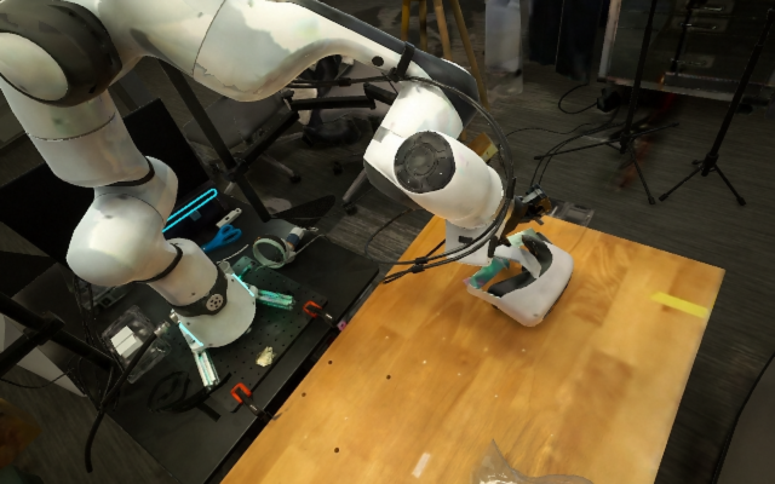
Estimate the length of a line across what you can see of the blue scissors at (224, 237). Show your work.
True span ≈ 9.4 cm
Edges: (209, 251), (235, 228)
Span in pixels = √((235 - 209)² + (251 - 228)²) = 35 px
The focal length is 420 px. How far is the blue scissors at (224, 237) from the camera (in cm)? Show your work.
Depth = focal length · true span / span in pixels = 420 · 9.4 / 35 = 112.8 cm
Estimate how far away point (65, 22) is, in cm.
39.6
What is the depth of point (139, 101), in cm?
197.1
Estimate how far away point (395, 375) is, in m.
0.832
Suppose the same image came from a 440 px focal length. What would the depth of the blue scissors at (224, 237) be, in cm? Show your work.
Depth = focal length · true span / span in pixels = 440 · 9.4 / 35 = 118.2 cm
